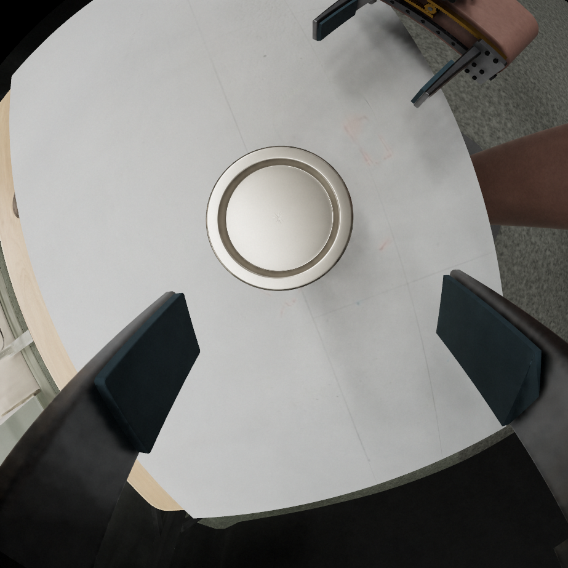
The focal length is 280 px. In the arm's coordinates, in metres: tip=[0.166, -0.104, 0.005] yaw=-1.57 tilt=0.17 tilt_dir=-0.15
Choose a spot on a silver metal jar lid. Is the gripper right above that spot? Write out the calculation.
Silver metal jar lid: pixel (259, 201)
Spot straight below the gripper: (310, 282)
Offset right in the picture ≈ -0.022 m
Offset up in the picture ≈ 0.041 m
Picture right, in the arm's axes = (cos(yaw), sin(yaw)) = (cos(-1.57), sin(-1.57)) = (0.001, -1.000)
Picture up, in the arm's axes = (-sin(yaw), cos(yaw)) = (1.000, 0.001)
Move = offset right × picture right + offset up × picture up = -0.022 × (0.001, -1.000) + 0.041 × (1.000, 0.001) = (0.041, 0.022) m
Target = tip + move = (0.166, -0.104) + (0.041, 0.022) = (0.207, -0.082) m
Length of the move = √(0.041² + 0.022²) = 0.047 m
Lined up (within 0.02 m)? 0.047 ≥ 0.02, so no
